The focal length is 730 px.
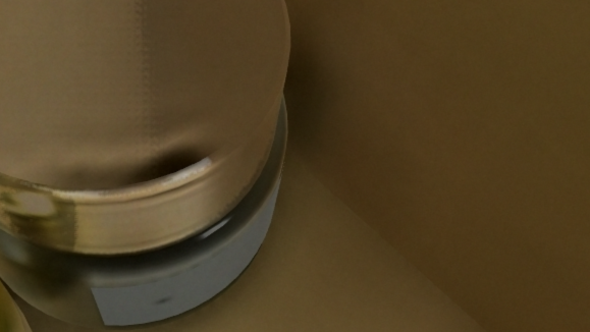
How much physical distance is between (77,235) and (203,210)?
17 millimetres

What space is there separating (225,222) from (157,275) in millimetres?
13

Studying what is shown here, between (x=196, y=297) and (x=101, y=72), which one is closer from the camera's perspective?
(x=101, y=72)

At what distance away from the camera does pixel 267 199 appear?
0.117 meters

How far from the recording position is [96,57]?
0.095 meters

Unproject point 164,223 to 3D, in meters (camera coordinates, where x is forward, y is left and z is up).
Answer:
(0.098, 0.018, -0.008)

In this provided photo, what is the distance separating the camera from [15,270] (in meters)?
0.110

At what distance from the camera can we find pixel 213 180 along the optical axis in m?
0.095

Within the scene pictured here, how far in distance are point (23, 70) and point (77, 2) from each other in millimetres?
13

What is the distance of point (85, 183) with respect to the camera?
0.284ft

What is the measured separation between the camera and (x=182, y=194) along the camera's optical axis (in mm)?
93

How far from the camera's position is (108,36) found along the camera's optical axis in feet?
0.319

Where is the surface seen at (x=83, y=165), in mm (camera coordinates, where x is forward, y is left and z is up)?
(88, 25, 0)

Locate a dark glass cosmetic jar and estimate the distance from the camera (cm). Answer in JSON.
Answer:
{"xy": [157, 287], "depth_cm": 11.1}

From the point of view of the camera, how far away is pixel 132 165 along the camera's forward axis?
0.291 feet

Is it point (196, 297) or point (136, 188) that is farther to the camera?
point (196, 297)
